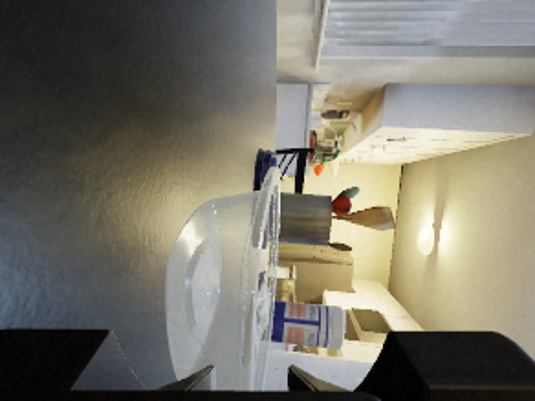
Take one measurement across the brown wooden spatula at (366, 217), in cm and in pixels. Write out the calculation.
Actual size ≈ 13.7 cm
Edge pixels: (331, 217), (393, 217)
Apparent size = 393 - 331 = 62 px
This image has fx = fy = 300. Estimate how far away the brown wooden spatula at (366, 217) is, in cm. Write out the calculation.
Depth = focal length × actual size / apparent size = 300 × 13.7 / 62 = 66.3 cm
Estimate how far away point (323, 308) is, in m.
0.75
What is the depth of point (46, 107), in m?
0.08
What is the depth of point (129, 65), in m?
0.12
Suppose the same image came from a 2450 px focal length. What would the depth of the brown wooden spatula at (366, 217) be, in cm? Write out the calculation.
Depth = focal length × actual size / apparent size = 2450 × 13.7 / 62 = 541.4 cm
